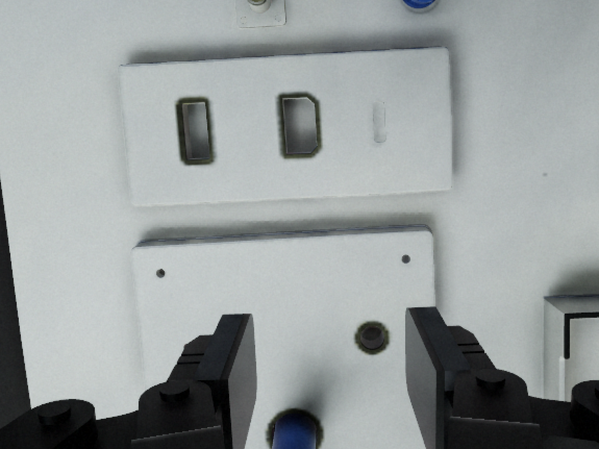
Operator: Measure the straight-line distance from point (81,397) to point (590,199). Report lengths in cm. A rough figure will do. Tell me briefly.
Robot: Looks like 21 cm.
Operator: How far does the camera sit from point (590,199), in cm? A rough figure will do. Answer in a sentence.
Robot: That's 24 cm.
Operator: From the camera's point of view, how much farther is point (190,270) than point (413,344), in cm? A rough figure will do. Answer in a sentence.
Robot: It's 9 cm farther away.
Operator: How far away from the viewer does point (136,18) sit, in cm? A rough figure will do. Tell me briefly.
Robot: Somewhere near 23 cm.
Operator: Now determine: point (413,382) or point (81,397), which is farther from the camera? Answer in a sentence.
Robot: Point (81,397) is the farther one.
